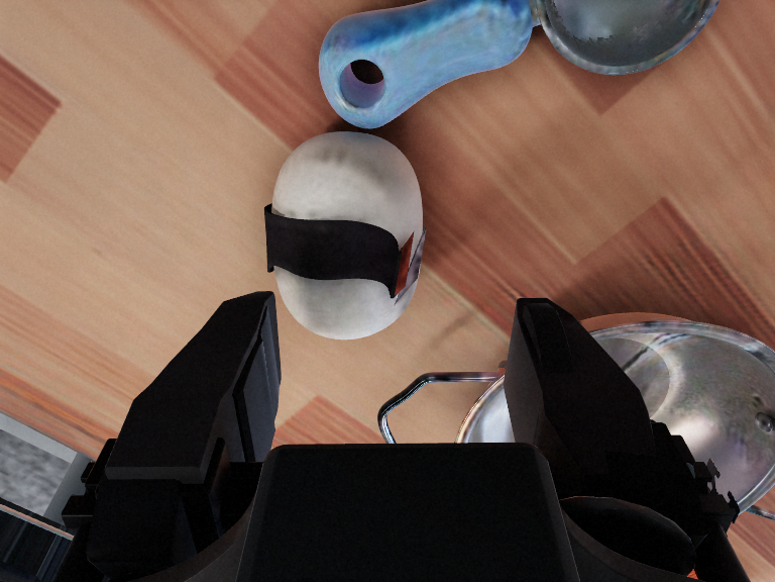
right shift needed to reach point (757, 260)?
yes
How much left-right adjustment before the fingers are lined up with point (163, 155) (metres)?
0.059 m left
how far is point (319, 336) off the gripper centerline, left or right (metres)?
0.023 m left
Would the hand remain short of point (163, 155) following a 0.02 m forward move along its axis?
yes
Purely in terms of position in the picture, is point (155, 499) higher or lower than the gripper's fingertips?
lower
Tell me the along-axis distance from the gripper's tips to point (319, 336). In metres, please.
0.047 m
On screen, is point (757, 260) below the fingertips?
no
